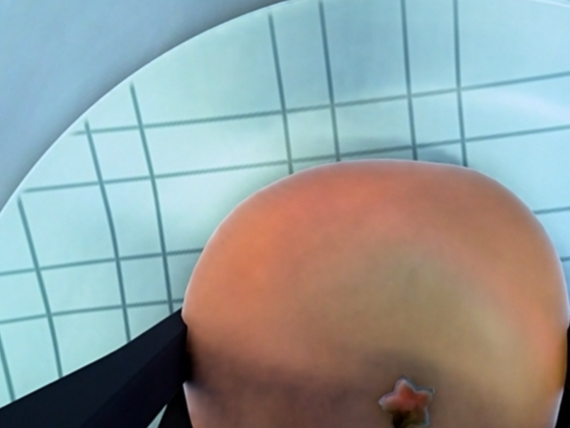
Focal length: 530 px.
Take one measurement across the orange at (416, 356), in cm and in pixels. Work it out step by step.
True size ~ 6.2 cm
Opposite edges: (185, 356), (567, 356)
Size in the image = 567 - 185 = 382 px
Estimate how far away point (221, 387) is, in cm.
8.2
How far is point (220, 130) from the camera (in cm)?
13.5
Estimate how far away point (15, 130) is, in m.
0.142
